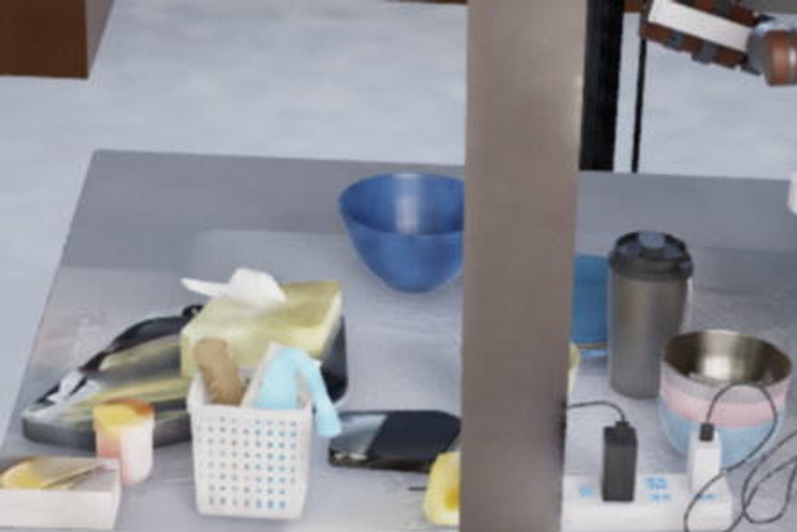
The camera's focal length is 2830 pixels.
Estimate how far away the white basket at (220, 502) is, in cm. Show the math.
True size: about 10.7 cm
Edges: (192, 441), (310, 449)
Size in pixels = sqrt((310 - 192)^2 + (449 - 441)^2) = 118 px
Distance from the camera = focal length * true size / size in pixels = 2830 * 10.7 / 118 = 256.6 cm
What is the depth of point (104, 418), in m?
2.633
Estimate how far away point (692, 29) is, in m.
3.000
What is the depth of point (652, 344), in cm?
285.2
